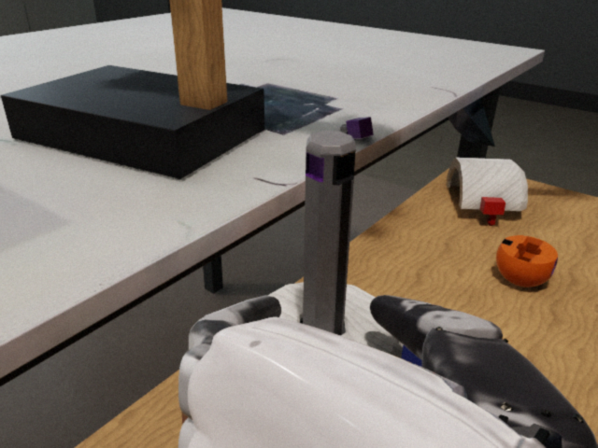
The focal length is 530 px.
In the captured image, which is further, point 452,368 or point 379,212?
point 379,212

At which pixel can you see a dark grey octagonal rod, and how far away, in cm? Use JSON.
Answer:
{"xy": [322, 307], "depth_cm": 21.9}

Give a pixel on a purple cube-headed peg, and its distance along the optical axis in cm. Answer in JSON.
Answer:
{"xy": [363, 125], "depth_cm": 47.4}

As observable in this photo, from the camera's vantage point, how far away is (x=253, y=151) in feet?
1.51

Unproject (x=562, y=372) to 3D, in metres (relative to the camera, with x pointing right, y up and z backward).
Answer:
(0.178, -0.101, -0.357)

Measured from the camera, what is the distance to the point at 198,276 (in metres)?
1.59

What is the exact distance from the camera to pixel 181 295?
4.955ft

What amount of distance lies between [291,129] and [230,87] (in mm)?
70

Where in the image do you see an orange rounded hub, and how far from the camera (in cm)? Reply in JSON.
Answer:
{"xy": [533, 253], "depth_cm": 45.6}

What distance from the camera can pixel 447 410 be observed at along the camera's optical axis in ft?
0.33

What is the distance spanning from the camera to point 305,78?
2.225 ft

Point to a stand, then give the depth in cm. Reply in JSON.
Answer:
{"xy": [112, 106], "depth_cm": 43.1}

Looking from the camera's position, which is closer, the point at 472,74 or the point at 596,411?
the point at 596,411

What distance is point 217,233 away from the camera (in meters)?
0.35

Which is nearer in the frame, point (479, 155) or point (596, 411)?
point (596, 411)

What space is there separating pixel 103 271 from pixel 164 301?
1.23 metres

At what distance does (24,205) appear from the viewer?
1.206 ft

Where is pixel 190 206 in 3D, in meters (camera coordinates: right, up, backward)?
(-0.076, 0.012, -0.369)

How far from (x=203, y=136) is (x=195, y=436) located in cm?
31.3

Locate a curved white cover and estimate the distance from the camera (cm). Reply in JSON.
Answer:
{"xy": [495, 185], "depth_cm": 53.1}

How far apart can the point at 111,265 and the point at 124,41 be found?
68.5cm

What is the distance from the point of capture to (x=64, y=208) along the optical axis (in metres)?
0.36
